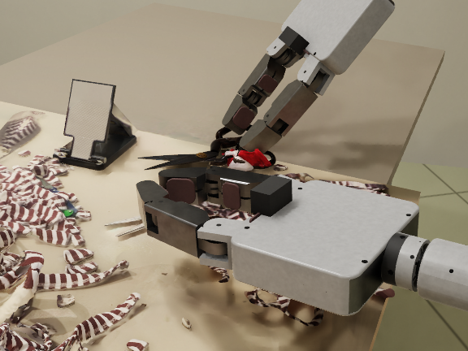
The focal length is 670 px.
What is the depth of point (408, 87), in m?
1.358
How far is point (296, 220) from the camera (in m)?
0.626
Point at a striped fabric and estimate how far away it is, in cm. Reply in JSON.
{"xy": [19, 127], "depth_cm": 103.2}
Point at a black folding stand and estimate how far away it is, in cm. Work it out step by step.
Pixel: (87, 103)
Endpoints: (89, 168), (111, 84)
Apparent size = √((111 - 89)² + (168 - 84)²) = 87 px
True size ≈ 12.1 cm
Depth = focal length · true size / apparent size = 670 · 12.1 / 87 = 93.2 cm
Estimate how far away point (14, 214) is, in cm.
79.9
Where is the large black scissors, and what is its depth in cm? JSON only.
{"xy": [245, 164], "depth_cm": 96.7}
